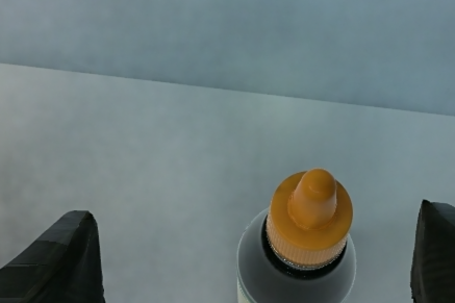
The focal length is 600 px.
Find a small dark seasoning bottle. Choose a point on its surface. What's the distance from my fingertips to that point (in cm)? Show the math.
Where the fingertips would meet: pixel (257, 247), depth ≈ 11.9 cm
Small dark seasoning bottle: pixel (269, 302), depth ≈ 25.7 cm
Ahead = object depth - fingertip depth = 25.7 - 11.9 = 13.8 cm
Right of the fingertips ≈ 0.3 cm
Down from the fingertips ≈ 6.0 cm
Straight-line distance = sqrt(ahead^2 + right^2 + down^2) = sqrt(13.8^2 + 0.3^2 + 6.0^2) = 15.1 cm
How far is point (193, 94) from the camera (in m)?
0.416
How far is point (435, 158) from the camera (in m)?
0.398
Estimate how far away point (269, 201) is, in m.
0.379
